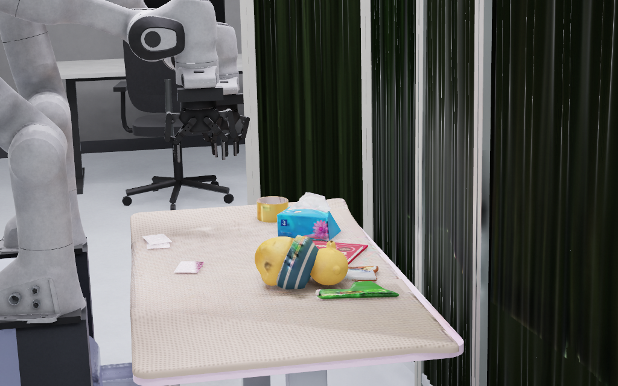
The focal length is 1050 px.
camera depth of the yellow plush toy at x=306, y=262	2.3 m
the green snack packet at x=356, y=292 camera distance	2.2 m
sensor-to-surface at x=165, y=369 distance	1.9 m
nearer to lens (the surface at x=31, y=77 / the surface at x=49, y=364)	the surface at x=49, y=364
the surface at x=201, y=93 z distance from camera	2.1 m
the surface at x=321, y=324 depth estimate	2.1 m
